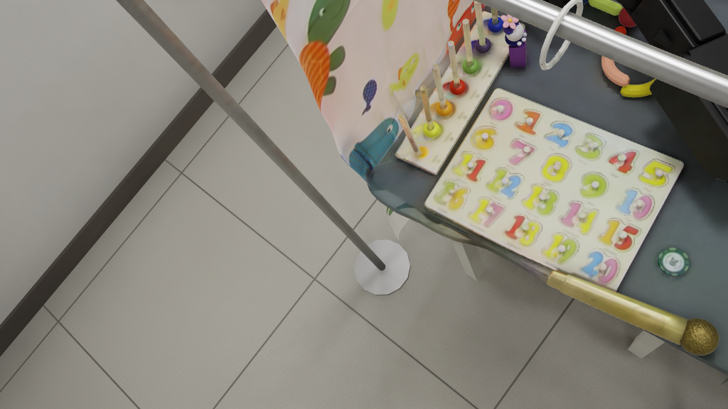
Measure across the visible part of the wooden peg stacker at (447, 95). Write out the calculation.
Physical size ≈ 28.7 cm
Edge pixels: (407, 162), (497, 13)
Apparent size = √((497 - 407)² + (162 - 13)²) = 174 px
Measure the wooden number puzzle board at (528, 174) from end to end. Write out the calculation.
Physical size ≈ 30.5 cm
Edge pixels: (461, 143), (649, 230)
Apparent size = √((649 - 461)² + (230 - 143)²) = 207 px
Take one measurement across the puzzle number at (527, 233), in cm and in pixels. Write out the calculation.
Physical size ≈ 4.3 cm
Edge pixels: (511, 225), (537, 238)
Apparent size = √((537 - 511)² + (238 - 225)²) = 29 px
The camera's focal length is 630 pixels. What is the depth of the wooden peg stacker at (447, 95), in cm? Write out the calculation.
Depth = focal length · physical size / apparent size = 630 · 28.7 / 174 = 103.9 cm
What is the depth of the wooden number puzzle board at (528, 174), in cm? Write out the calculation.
Depth = focal length · physical size / apparent size = 630 · 30.5 / 207 = 92.8 cm
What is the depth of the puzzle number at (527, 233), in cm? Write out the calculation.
Depth = focal length · physical size / apparent size = 630 · 4.3 / 29 = 93.4 cm
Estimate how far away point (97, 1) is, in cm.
158.6
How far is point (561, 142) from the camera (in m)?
0.969
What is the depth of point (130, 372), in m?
1.850
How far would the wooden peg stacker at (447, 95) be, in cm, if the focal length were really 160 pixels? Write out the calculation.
Depth = focal length · physical size / apparent size = 160 · 28.7 / 174 = 26.4 cm
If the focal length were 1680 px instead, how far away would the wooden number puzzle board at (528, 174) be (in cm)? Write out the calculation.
Depth = focal length · physical size / apparent size = 1680 · 30.5 / 207 = 247.5 cm
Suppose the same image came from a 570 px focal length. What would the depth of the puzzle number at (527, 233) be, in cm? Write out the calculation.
Depth = focal length · physical size / apparent size = 570 · 4.3 / 29 = 84.5 cm
